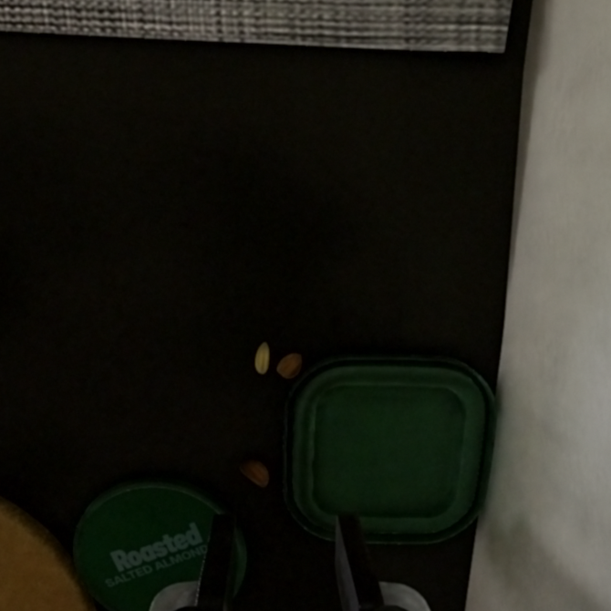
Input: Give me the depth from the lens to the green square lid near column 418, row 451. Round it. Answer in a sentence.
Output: From the lens, the green square lid near column 418, row 451 is about 0.22 metres away.
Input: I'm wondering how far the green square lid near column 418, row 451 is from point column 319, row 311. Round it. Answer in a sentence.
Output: distance from point column 319, row 311 to the green square lid near column 418, row 451 is roughly 0.08 metres
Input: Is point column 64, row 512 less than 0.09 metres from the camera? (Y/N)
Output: N
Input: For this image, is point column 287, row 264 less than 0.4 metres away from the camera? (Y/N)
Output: Y
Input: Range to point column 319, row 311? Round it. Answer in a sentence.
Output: Point column 319, row 311 lies at roughly 0.21 metres from the camera.
